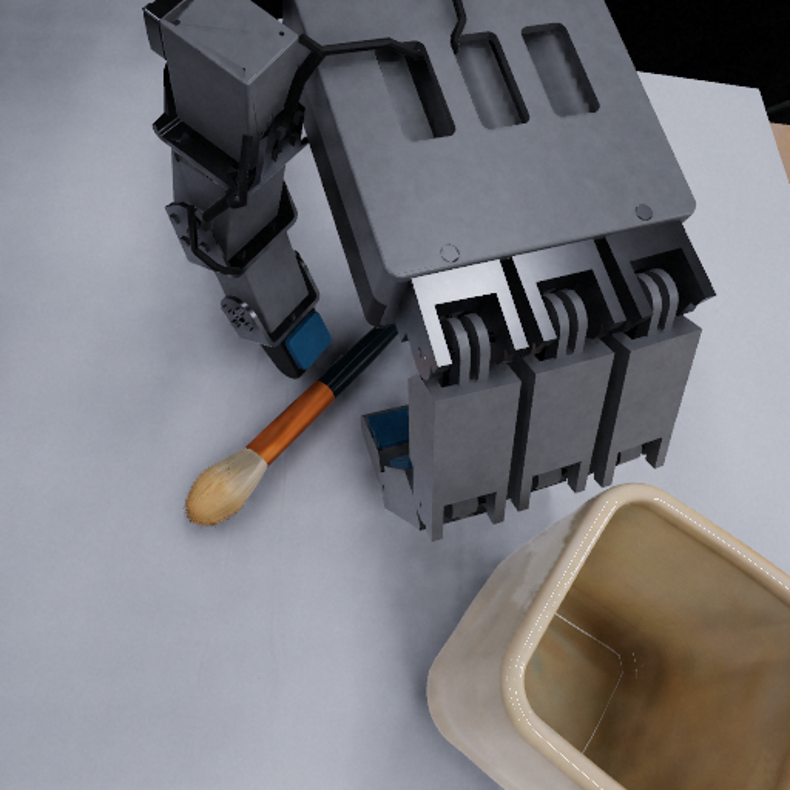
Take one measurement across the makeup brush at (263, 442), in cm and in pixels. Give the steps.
True size ~ 10.6 cm
Endpoints: (192, 522), (352, 345)
Apparent size = sqrt((352 - 192)**2 + (522 - 345)**2) = 239 px
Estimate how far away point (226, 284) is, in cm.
27.4
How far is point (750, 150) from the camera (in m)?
0.44
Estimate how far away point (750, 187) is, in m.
0.43
